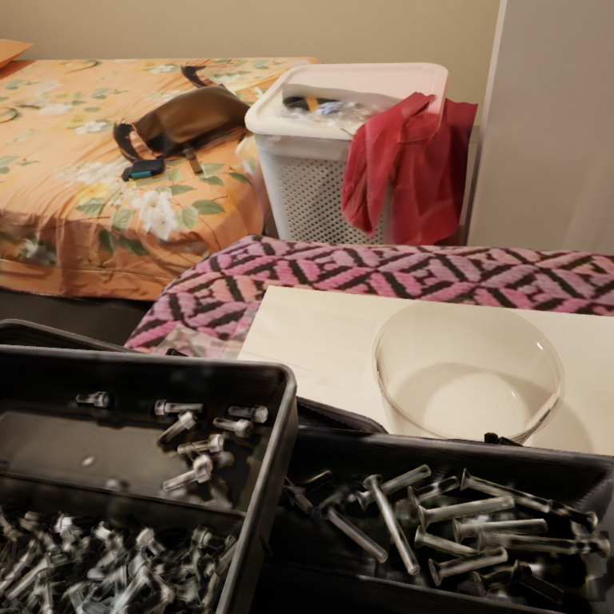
- What distance is there between the point at (307, 178) and the white laundry basket seen at (314, 157)? No need to be exact. Write numbers in words.
- Two inches
- Estimate, in the real 3D scene, the distance from the point at (544, 67) to the point at (586, 608). No need to be exact. Write numbers in words.
- Thirty-seven inches
- Which of the point at (544, 67) and the point at (307, 178) is at the greater distance from the camera?
- The point at (307, 178)
